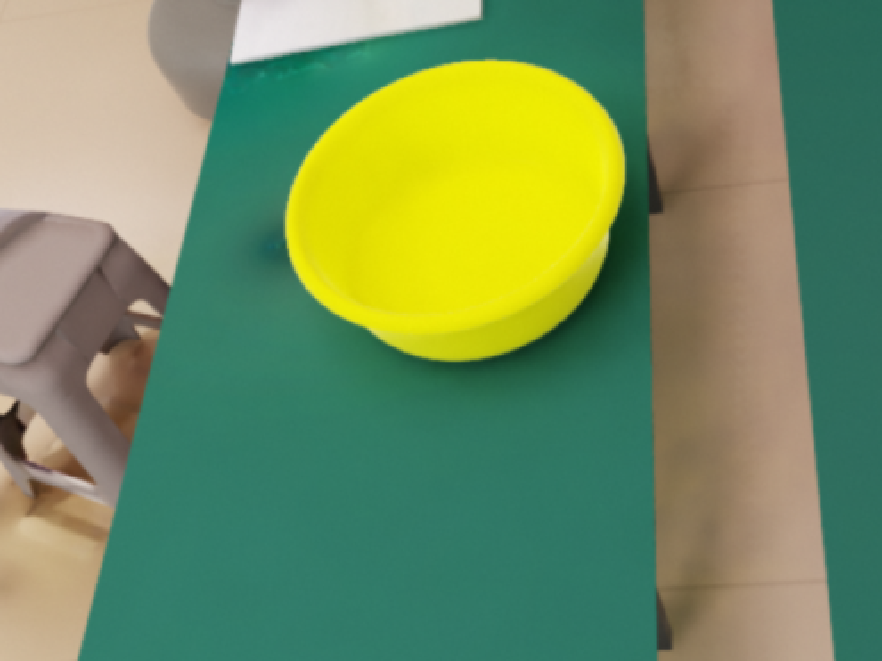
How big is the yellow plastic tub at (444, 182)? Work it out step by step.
True size ≈ 38.0 cm
Opposite edges: (388, 343), (527, 64)
Size in the image = √((527 − 388)² + (343 − 64)²) = 312 px
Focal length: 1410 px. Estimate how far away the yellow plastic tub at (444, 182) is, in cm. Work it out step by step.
Distance from the camera = focal length × true size / size in the image = 1410 × 38.0 / 312 = 171.7 cm
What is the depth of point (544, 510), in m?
1.48
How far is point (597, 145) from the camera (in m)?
1.62
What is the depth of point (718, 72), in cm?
282.6
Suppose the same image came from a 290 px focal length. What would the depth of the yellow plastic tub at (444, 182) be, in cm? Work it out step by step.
Distance from the camera = focal length × true size / size in the image = 290 × 38.0 / 312 = 35.3 cm
